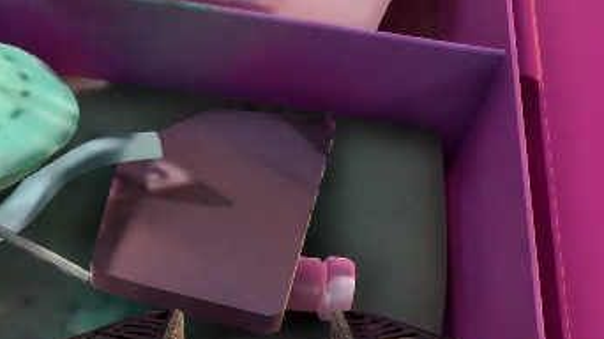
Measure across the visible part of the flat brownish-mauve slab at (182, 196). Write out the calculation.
True size ≈ 4.0 cm
Endpoints: (113, 177), (307, 230)
Size in pixels = √((307 − 113)² + (230 − 177)²) = 201 px
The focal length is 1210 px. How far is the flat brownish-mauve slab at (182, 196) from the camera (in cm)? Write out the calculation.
Depth = focal length × true size ÷ size in pixels = 1210 × 4.0 ÷ 201 = 24.1 cm
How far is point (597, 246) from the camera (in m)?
0.26
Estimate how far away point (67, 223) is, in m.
0.25
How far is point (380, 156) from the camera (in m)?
0.27
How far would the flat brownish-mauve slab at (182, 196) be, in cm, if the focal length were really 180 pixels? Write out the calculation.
Depth = focal length × true size ÷ size in pixels = 180 × 4.0 ÷ 201 = 3.6 cm
